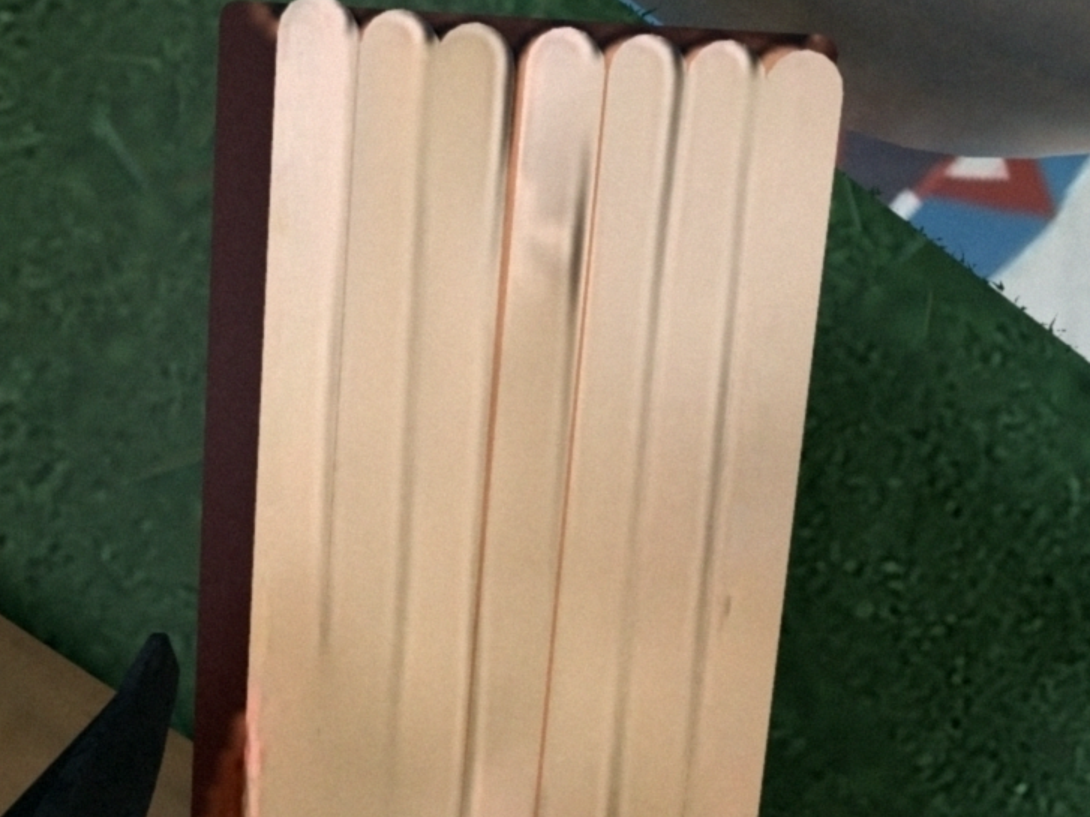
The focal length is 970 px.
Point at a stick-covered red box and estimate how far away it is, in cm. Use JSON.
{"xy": [637, 266], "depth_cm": 11.4}
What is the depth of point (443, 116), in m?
0.112
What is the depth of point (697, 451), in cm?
11.7
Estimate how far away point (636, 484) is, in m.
0.118
